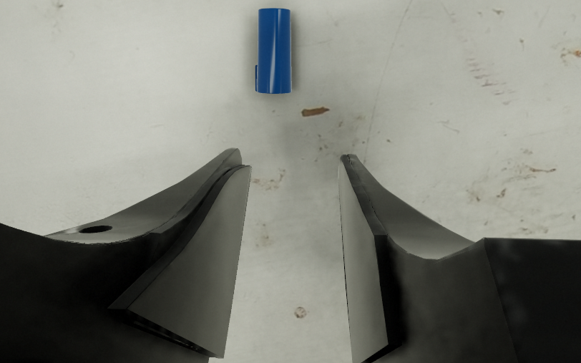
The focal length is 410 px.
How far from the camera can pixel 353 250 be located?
0.112 meters

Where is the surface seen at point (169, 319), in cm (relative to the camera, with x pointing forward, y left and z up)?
(7.5, 2.2, -2.5)

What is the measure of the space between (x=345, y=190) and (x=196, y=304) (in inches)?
2.30

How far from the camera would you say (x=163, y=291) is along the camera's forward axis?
7.1 centimetres

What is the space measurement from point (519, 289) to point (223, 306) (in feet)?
0.321

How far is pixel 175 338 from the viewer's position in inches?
3.33

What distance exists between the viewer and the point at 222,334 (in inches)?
4.75

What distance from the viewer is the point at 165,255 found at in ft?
0.248

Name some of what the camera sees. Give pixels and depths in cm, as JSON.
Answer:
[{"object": "blue pen cap", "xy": [276, 44], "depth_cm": 17.1}]

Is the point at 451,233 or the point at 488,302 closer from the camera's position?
the point at 488,302

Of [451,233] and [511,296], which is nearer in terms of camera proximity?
[511,296]

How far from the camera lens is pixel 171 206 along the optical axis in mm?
93

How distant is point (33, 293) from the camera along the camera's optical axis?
0.045 metres

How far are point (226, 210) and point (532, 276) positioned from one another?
0.091 metres

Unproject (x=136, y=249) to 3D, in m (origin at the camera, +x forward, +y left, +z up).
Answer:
(0.069, 0.026, -0.011)

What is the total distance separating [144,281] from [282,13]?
136 mm

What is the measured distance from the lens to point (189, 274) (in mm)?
85

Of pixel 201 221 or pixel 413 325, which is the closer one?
pixel 413 325
